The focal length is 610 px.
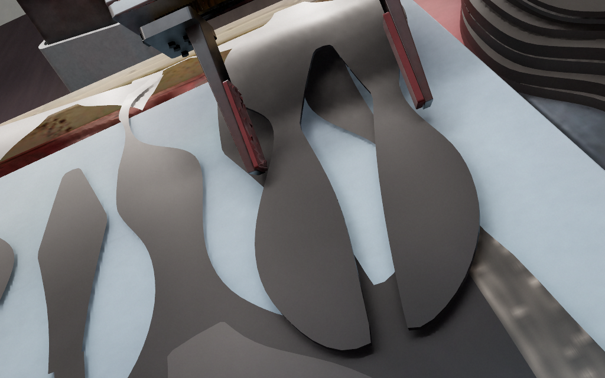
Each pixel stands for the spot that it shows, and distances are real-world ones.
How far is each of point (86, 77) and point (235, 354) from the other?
650mm

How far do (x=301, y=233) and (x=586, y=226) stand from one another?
10.7 centimetres

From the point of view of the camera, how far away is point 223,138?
1.107 ft

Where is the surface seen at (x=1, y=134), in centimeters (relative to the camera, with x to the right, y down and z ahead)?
(-24.2, -4.4, 48.7)

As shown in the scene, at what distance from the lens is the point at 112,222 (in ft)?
1.056

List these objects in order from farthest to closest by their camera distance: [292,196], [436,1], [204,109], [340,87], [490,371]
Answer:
[436,1] → [204,109] → [340,87] → [292,196] → [490,371]

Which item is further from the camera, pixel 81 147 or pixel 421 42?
pixel 81 147

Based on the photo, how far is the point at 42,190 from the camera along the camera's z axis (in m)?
0.377

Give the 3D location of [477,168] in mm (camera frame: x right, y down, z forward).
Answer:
(73, -8, 252)

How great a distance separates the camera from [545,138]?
0.821ft

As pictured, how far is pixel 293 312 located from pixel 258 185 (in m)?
0.092

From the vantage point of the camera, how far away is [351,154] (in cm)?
29.0

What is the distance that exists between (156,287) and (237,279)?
0.039m

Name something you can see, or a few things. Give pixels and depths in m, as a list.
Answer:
- sole [592,65]: 0.306 m

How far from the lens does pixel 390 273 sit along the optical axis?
228 millimetres

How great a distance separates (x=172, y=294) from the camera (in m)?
0.260

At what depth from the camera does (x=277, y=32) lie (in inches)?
15.78

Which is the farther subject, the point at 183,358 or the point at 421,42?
the point at 421,42
